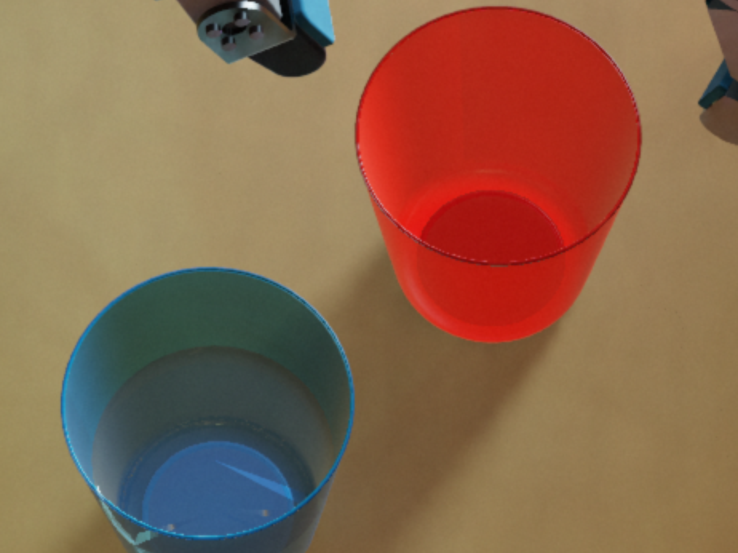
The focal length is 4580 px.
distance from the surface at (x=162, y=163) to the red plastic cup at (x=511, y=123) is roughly 10cm
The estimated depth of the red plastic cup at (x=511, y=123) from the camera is 131cm.
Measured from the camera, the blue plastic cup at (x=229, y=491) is 125cm away.
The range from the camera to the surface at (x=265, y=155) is 133cm.
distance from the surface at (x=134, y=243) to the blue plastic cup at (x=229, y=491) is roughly 11cm
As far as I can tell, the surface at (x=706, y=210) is 133cm from the camera.
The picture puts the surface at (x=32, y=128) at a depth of 134cm.
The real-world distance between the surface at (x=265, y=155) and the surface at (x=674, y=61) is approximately 12cm.
